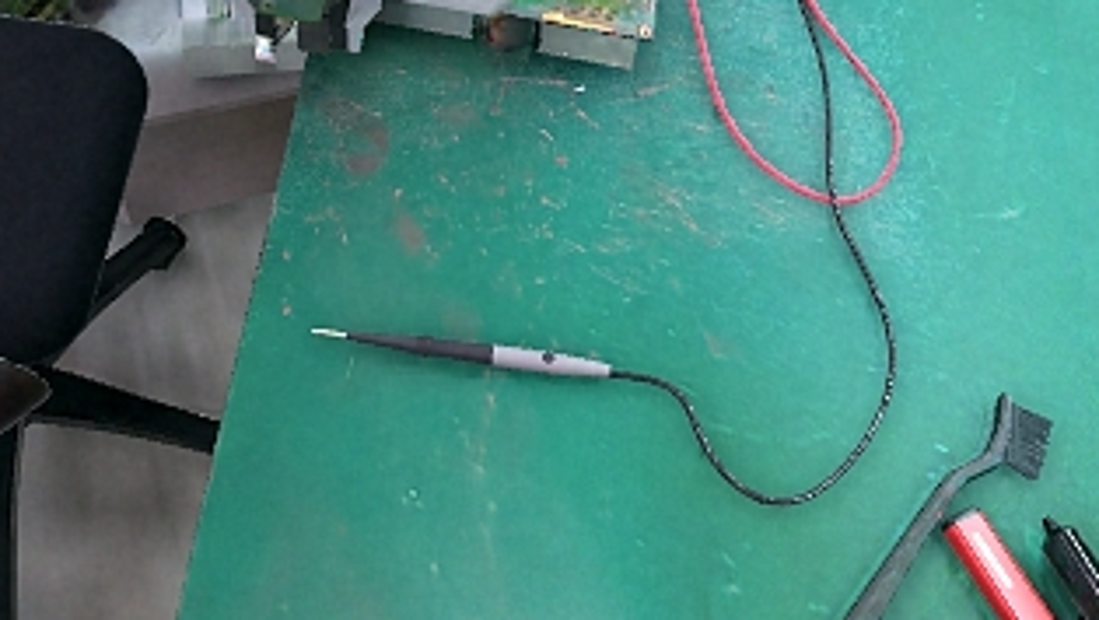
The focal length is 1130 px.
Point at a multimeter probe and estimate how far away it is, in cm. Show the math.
Pixel: (400, 345)
Endpoints: (322, 334), (608, 369)
Apparent size = sqrt((608 - 322)**2 + (369 - 334)**2) = 288 px
Real size ~ 13.0 cm
Distance = focal length * real size / apparent size = 1130 * 13.0 / 288 = 51.0 cm
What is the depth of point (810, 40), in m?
0.683
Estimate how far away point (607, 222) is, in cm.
58.3
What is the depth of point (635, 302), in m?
0.561
